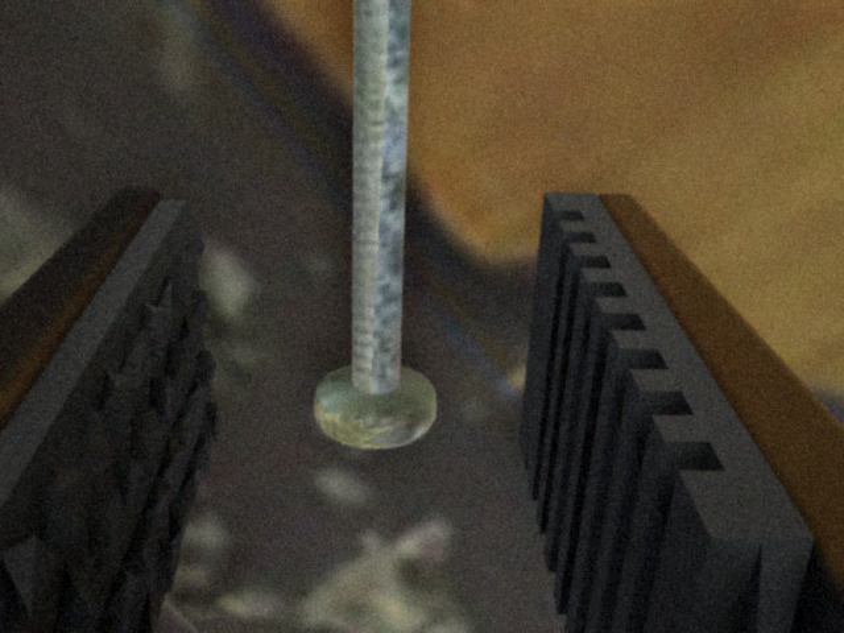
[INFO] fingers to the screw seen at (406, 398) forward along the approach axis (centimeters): 0.6
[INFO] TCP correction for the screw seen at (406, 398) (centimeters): 0.2 right, 1.2 down
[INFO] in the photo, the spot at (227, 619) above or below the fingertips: below
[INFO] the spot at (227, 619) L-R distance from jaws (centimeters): 1.9 left
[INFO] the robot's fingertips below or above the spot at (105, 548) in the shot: above
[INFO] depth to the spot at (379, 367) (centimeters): 8.0
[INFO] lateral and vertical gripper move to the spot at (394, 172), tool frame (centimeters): 0.2 right, 1.1 up
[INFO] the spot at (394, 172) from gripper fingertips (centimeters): 1.4
